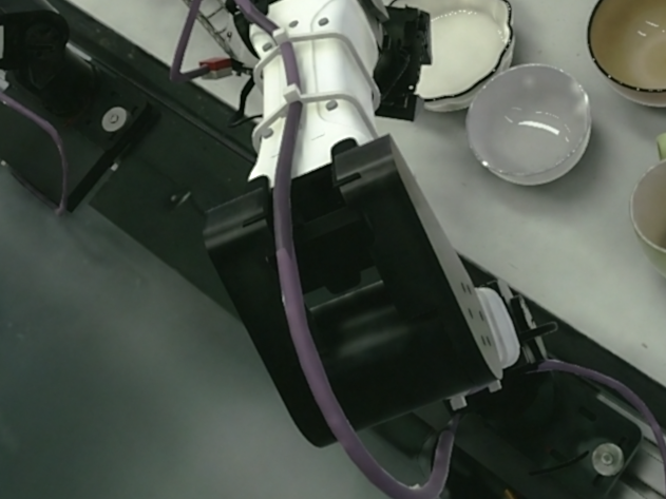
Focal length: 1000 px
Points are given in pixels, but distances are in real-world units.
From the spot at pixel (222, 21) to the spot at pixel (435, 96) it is 29 cm.
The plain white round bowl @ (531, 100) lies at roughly 91 cm from the camera.
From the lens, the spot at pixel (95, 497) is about 95 cm away.
